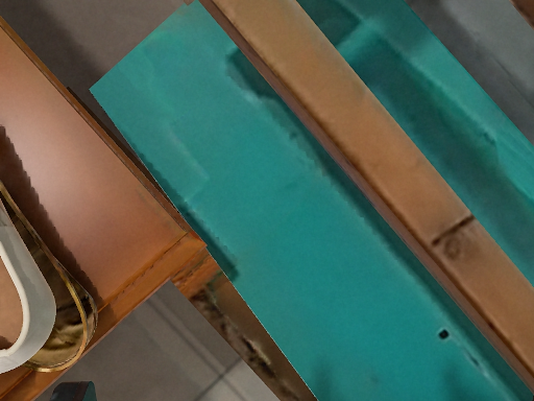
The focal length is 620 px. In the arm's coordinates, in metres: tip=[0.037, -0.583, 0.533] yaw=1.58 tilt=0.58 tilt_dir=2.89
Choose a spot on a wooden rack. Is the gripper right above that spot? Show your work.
Wooden rack: pixel (290, 71)
Where the gripper would land: (197, 276)
Offset right in the picture ≈ 0.038 m
Offset up in the picture ≈ 0.127 m
Picture right, in the arm's axes = (cos(yaw), sin(yaw)) = (cos(1.58), sin(1.58)) = (-0.009, 1.000)
Picture up, in the arm's axes = (-sin(yaw), cos(yaw)) = (-1.000, -0.009)
Move = offset right × picture right + offset up × picture up = 0.038 × (-0.009, 1.000) + 0.127 × (-1.000, -0.009) = (-0.127, 0.037) m
New position = tip + move = (0.037, -0.583) + (-0.127, 0.037) = (-0.090, -0.546) m
Distance to move = √((-0.127)² + 0.037²) = 0.132 m
Lined up (within 0.02 m)? 0.132 ≥ 0.02, so no
